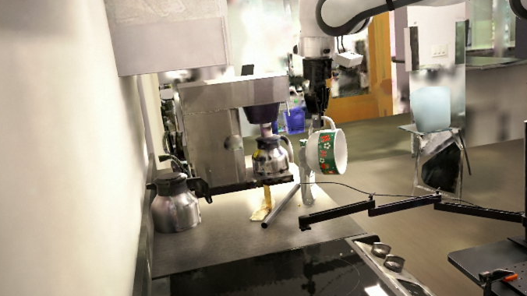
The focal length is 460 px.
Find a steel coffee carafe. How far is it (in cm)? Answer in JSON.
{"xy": [172, 199], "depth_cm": 152.5}
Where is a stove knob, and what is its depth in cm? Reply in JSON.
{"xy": [393, 260], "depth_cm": 120.4}
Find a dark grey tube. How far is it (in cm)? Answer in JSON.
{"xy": [284, 202], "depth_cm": 166.2}
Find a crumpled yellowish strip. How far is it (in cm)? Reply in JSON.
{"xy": [267, 199], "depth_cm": 160.5}
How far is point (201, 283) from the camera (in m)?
1.200
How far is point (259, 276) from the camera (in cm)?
120.2
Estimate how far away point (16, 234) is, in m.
0.418
